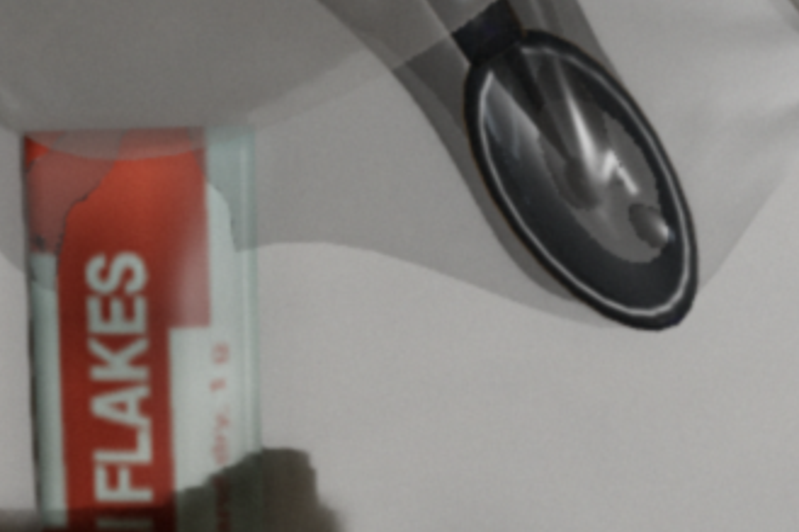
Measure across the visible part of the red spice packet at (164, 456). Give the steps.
True span ≈ 2.5 cm
Edges: (38, 462), (262, 453)
Span in pixels = √((262 - 38)² + (462 - 453)²) = 224 px
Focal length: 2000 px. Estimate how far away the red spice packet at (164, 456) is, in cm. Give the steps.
Depth = focal length · true span / span in pixels = 2000 · 2.5 / 224 = 22.3 cm
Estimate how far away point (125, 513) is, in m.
0.226
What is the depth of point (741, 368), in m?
0.228
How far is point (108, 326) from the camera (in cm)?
22.2
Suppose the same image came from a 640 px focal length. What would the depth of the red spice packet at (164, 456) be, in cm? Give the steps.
Depth = focal length · true span / span in pixels = 640 · 2.5 / 224 = 7.1 cm
